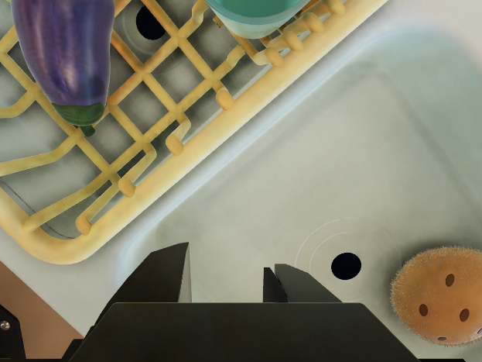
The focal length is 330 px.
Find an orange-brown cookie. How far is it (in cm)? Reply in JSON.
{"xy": [427, 298], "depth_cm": 16.8}
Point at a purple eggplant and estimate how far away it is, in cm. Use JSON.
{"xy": [80, 87], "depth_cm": 13.9}
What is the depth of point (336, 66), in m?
0.117
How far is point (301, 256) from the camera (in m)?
0.198
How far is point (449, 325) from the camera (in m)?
0.167
